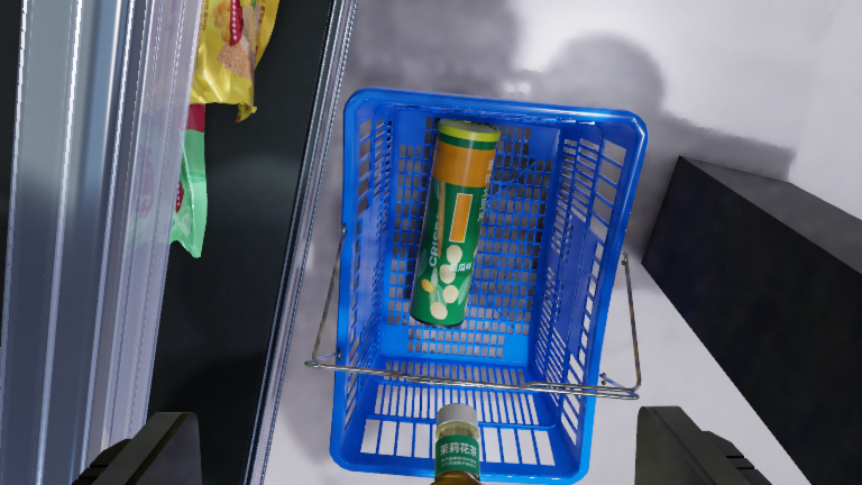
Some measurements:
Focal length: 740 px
Operator: Measure how far the point at (851, 344) is from the gripper's fingertips. A rough figure will do.
Robot: That's about 45 cm.
Operator: How far past the fingertips, in the pointing direction, is the point at (1, 239)? A rough figure will do.
Robot: 10 cm more.
Operator: In this wrist-cam shot, should you move up or down to point straight at the point at (1, 239)?
Robot: Direction: up.
Operator: On which side, left or right, of the fingers is the point at (1, 239)?
Robot: That's left.
